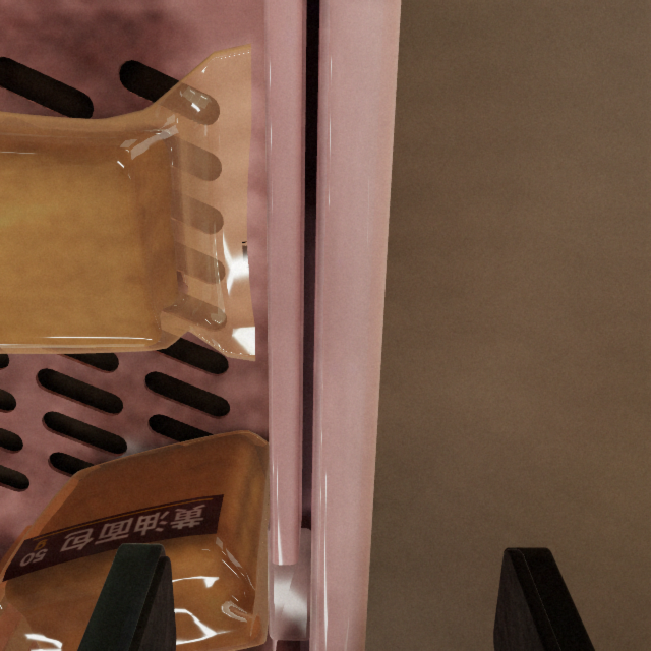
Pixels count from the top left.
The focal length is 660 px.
<question>dist the spot at (349, 586) to the bread pack at (171, 251), in millimetres? Answer in JSON.</question>
<answer>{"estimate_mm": 125}</answer>
<question>Which is farther out, the bread pack at (171, 251) or the spot at (349, 160)? Answer in JSON.</question>
<answer>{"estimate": "bread pack at (171, 251)"}</answer>
<question>Which lies at the greater depth: the spot at (461, 337) or the spot at (459, 19)? Answer in JSON.</question>
<answer>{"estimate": "spot at (461, 337)"}</answer>
<question>Find the difference in distance from the camera, the spot at (476, 637) versus the spot at (465, 47). In millimetres, please. Answer in JSON.</question>
<answer>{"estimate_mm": 88}</answer>
<question>Say the depth of the spot at (504, 359). In millimetres, please. Answer in JSON.</question>
<answer>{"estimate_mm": 251}</answer>
